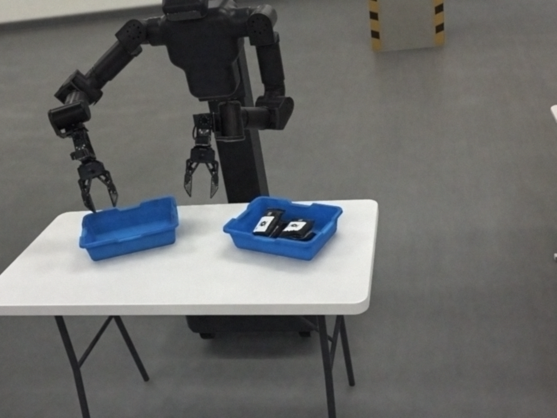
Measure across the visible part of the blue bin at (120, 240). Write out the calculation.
Real size ~ 32.0 cm
Edges: (79, 240), (178, 218)
Size in pixels = sqrt((178 - 79)**2 + (240 - 218)**2) = 101 px
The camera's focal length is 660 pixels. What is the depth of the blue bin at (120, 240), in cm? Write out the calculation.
Depth = focal length * real size / size in pixels = 660 * 32.0 / 101 = 209.1 cm
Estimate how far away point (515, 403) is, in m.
2.343
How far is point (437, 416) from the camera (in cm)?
234.5
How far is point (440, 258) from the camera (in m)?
3.235
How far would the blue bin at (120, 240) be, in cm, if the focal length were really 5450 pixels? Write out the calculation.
Depth = focal length * real size / size in pixels = 5450 * 32.0 / 101 = 1726.7 cm
